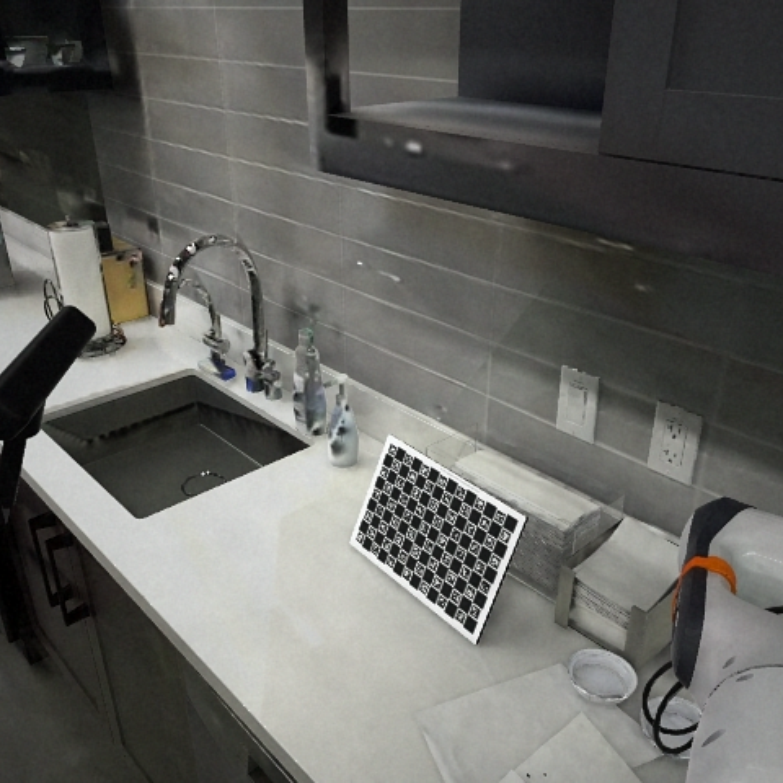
The shallow white container near (619, 671) is roughly 9.0 cm across.
The camera's distance to the soap dispenser near (346, 434) comes out to 153.2 cm.
